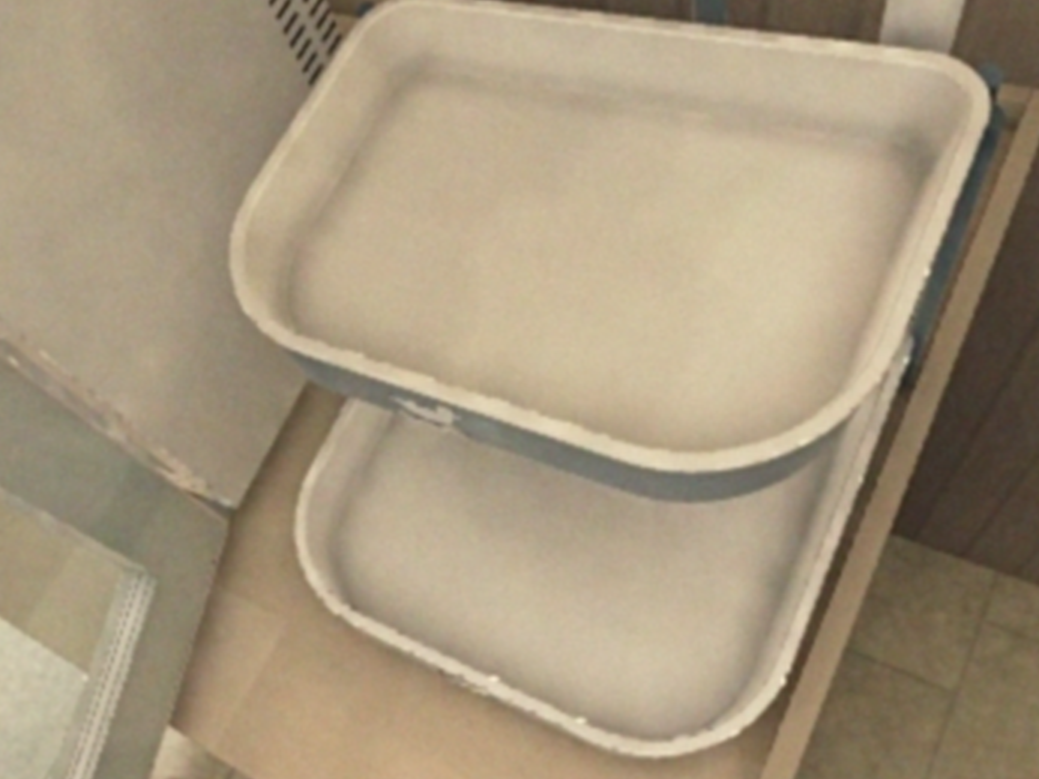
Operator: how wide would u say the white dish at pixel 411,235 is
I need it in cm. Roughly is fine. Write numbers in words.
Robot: Thirty-four centimetres.
